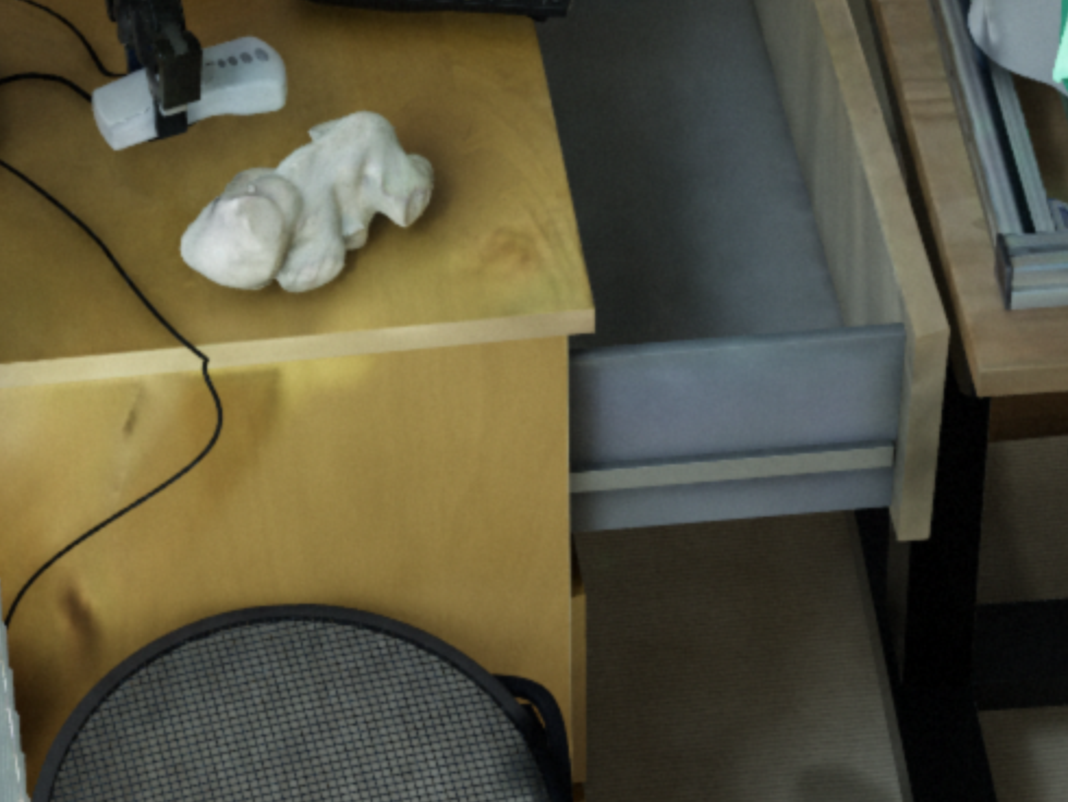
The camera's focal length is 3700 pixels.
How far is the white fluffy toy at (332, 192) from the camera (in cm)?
261.6
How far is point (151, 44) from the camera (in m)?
2.460
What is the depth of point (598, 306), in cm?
283.3
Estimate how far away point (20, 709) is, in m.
2.696
